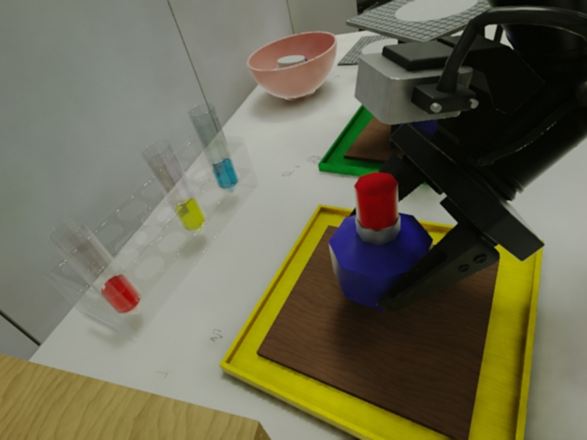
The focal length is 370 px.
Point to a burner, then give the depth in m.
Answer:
(357, 250), 0.253 m

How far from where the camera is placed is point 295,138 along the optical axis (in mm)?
546

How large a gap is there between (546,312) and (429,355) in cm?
9.3

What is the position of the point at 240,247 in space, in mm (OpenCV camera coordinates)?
(-58, 30, 403)

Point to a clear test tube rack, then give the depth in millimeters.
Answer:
[173, 260], 361 millimeters

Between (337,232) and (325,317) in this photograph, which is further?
(325,317)

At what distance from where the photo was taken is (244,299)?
0.350m

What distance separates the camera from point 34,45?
1.090ft

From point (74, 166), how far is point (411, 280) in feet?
1.152

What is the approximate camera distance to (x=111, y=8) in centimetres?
40.7

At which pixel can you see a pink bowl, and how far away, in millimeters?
[307,78], 574 millimeters

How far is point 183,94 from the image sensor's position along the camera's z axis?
1.746 feet

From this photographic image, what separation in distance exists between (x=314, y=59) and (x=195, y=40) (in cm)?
18.0

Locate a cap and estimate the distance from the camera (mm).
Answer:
(380, 210), 232 mm

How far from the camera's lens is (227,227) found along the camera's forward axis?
0.433 m

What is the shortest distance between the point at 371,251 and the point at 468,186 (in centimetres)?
6.9

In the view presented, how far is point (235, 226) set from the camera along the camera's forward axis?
1.412 feet

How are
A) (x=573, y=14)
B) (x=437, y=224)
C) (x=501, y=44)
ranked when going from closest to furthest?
(x=573, y=14)
(x=501, y=44)
(x=437, y=224)

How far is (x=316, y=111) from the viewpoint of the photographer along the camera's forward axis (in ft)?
1.943

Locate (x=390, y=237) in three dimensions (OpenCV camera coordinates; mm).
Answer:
(61, 11, 247)

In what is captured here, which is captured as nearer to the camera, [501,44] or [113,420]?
[113,420]
